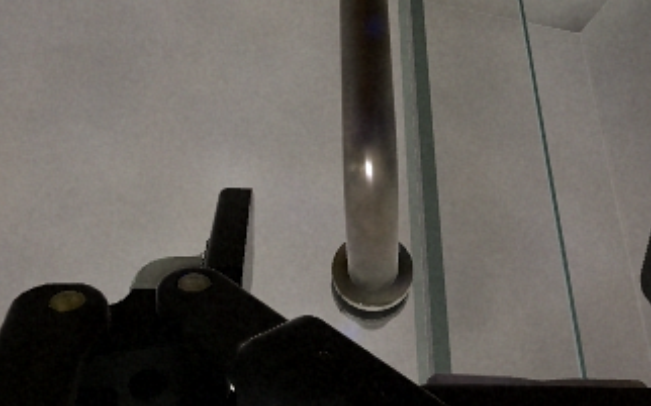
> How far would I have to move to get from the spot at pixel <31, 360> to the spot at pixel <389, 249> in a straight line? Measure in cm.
17.3 centimeters.
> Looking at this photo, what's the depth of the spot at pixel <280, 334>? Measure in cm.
9.7 centimeters.
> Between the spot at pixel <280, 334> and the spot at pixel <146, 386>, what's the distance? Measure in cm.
2.9 centimeters.
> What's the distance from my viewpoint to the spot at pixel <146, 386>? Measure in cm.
11.4 centimeters.
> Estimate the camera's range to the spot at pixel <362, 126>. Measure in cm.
25.0 centimeters.
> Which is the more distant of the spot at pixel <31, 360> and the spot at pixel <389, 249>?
The spot at pixel <389, 249>.
